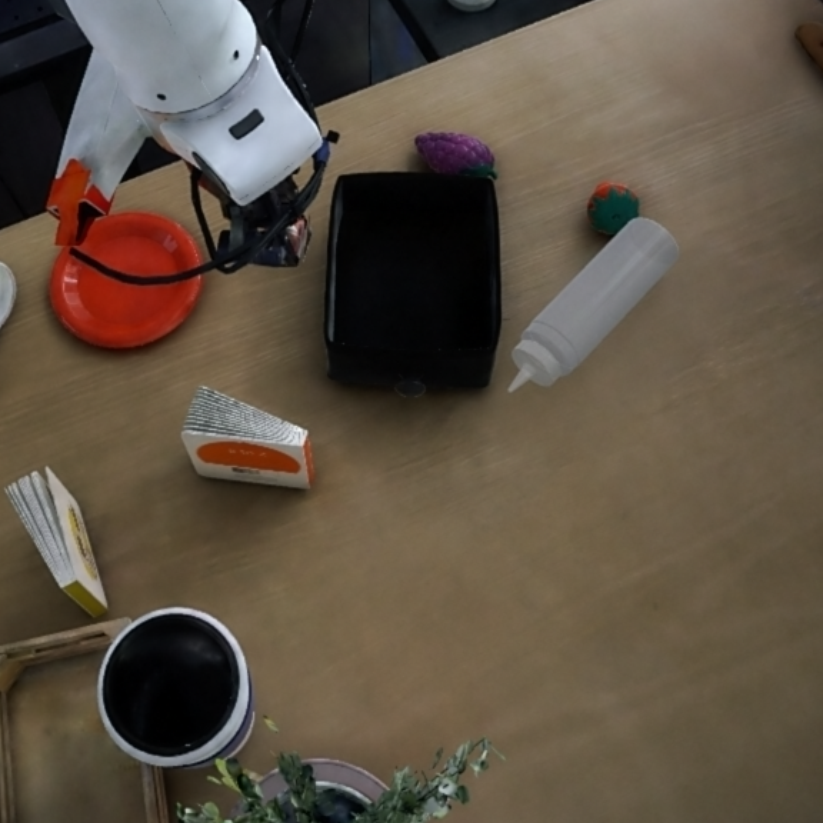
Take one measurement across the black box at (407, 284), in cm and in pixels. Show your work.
Physical size ~ 14.0 cm
Edge pixels: (325, 284), (501, 284)
Size in pixels = 501 - 325 = 176 px
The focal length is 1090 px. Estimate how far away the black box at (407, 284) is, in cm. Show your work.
Distance from the camera = focal length * physical size / size in pixels = 1090 * 14.0 / 176 = 86.7 cm
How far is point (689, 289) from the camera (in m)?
0.926
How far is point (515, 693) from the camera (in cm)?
78.3
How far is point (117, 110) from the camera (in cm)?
70.0
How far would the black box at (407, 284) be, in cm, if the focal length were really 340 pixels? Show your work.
Distance from the camera = focal length * physical size / size in pixels = 340 * 14.0 / 176 = 27.0 cm
